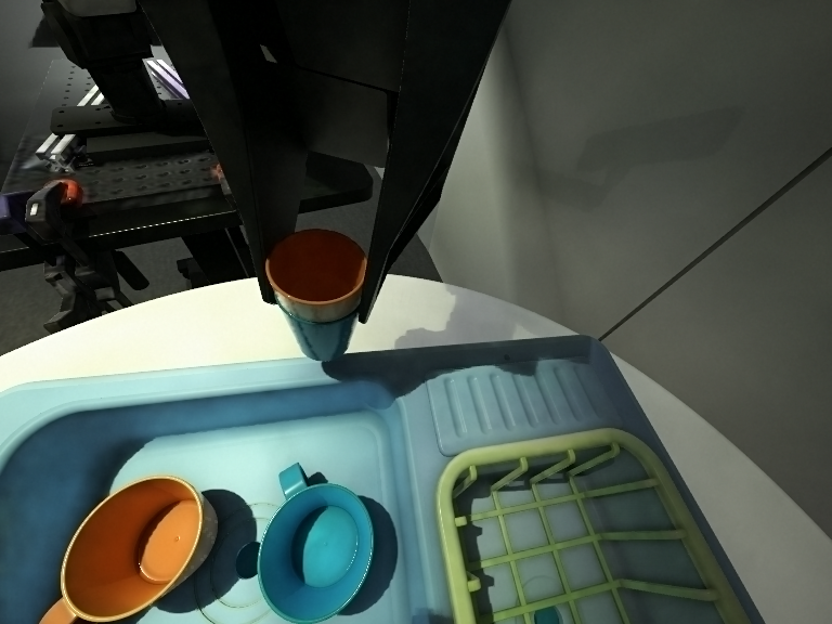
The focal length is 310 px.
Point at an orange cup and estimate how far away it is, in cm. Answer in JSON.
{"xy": [106, 582], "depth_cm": 16.0}
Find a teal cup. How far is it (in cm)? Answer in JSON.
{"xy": [309, 341], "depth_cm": 15.1}
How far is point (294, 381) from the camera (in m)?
0.19
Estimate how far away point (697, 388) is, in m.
0.64
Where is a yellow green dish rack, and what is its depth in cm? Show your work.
Pixel: (702, 553)
Edges: (437, 525), (697, 525)
Size in the image = 697 - 437 = 260 px
True size ≈ 14.3 cm
Distance from the camera = focal length · true size / size in the image = 310 · 14.3 / 260 = 17.1 cm
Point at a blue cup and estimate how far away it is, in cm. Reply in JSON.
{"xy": [316, 531], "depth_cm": 19.9}
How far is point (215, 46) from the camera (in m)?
0.08
